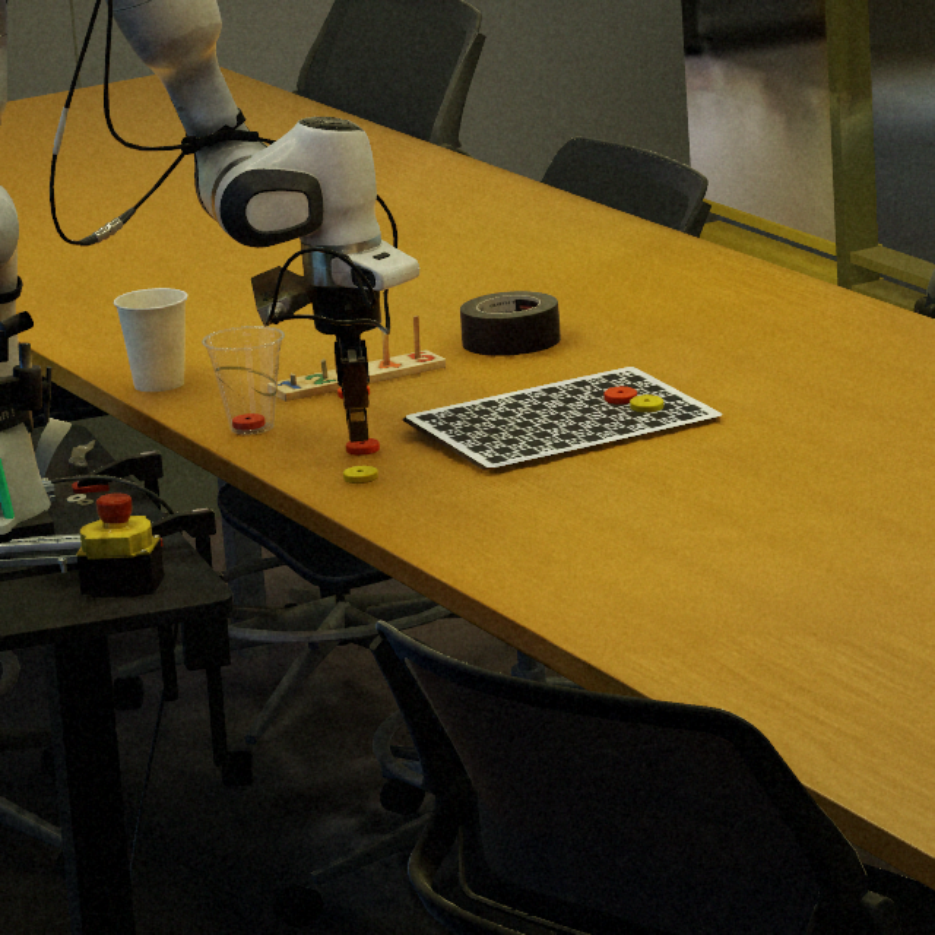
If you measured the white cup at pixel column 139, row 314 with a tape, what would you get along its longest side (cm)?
About 13 centimeters
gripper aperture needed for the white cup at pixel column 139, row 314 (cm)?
About 7 centimeters
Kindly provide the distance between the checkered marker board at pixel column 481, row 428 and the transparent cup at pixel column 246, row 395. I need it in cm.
About 28 centimeters
